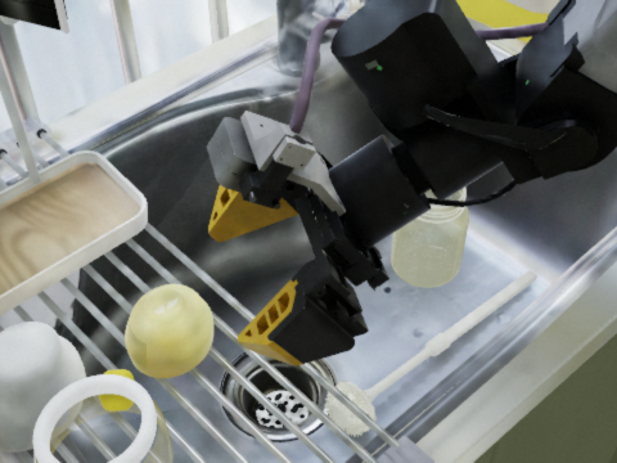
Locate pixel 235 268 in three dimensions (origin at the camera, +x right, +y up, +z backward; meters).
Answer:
(-0.077, -0.039, -0.961)

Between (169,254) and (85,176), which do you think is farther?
(169,254)

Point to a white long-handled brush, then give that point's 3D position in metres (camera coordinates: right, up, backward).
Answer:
(499, 299), at (0.194, -0.069, -0.921)

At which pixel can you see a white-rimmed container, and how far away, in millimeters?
(89, 392), 571 millimeters

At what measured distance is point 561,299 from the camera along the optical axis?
2.217ft

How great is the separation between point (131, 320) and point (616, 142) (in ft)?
1.073

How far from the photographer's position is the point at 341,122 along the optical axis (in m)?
0.918

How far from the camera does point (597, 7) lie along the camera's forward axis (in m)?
0.479

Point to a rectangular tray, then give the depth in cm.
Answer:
(64, 211), 71.6 cm

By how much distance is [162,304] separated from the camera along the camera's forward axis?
60.0 centimetres

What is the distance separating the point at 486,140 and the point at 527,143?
0.043 meters

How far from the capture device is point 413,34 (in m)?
0.502

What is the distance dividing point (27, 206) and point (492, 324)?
467 mm

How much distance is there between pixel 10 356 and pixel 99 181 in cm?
21.0

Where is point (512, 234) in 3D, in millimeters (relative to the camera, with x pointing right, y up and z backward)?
(218, -3, -969)

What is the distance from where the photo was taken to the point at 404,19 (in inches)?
19.68

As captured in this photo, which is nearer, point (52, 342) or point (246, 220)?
point (52, 342)

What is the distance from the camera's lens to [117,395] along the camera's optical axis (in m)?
0.587

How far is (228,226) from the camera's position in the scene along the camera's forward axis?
64.1cm

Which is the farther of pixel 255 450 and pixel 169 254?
pixel 169 254
